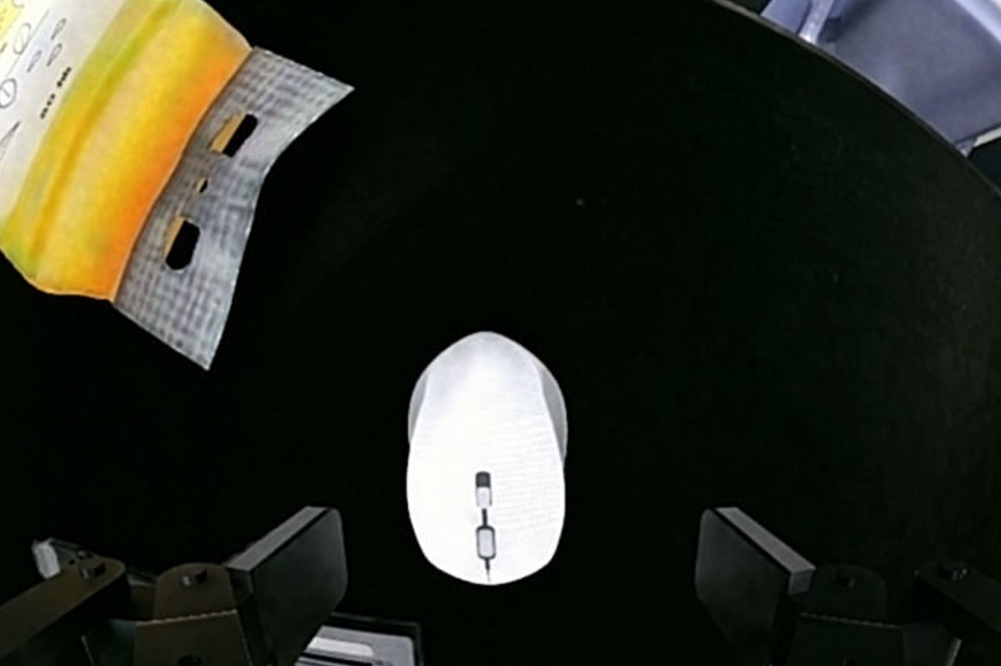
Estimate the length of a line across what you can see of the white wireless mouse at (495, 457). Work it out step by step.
True span ≈ 5.6 cm
Edge pixels: (409, 455), (564, 459)
Span in pixels = √((564 − 409)² + (459 − 455)²) = 155 px
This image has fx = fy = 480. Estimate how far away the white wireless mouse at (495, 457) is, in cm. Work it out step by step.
Distance = focal length × true span ÷ span in pixels = 480 × 5.6 ÷ 155 = 17.3 cm
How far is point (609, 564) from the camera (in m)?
0.199
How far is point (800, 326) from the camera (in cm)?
19.3
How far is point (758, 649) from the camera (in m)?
0.066
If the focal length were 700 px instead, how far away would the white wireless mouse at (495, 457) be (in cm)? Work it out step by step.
Distance = focal length × true span ÷ span in pixels = 700 × 5.6 ÷ 155 = 25.3 cm
